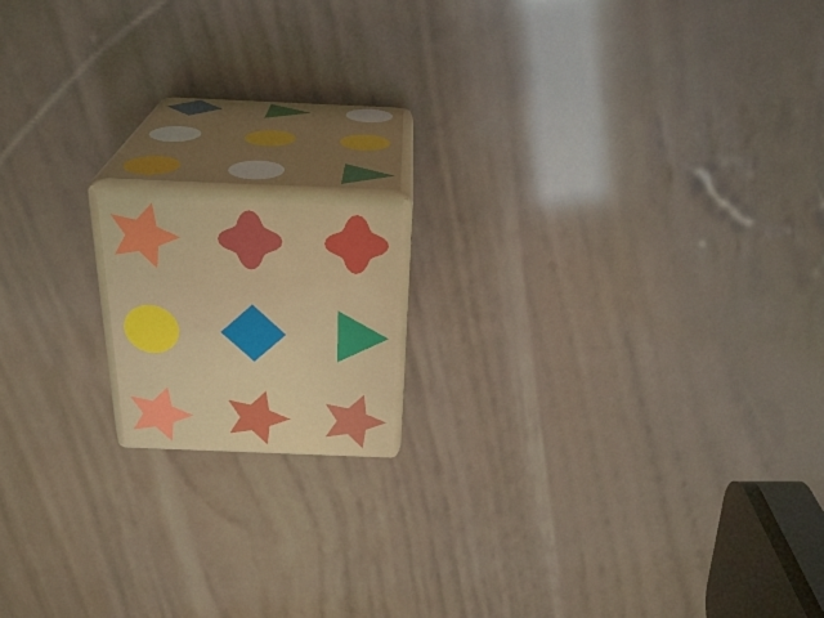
the multicoloured puzzle cube alignment move from the gripper's centerline: 26 mm to the left; 10 mm up
the spot at pixel (x=452, y=1) alignment move from the gripper's centerline: 18 mm to the right; 34 mm up
distance, fingertips to the spot at pixel (x=422, y=480): 160 mm
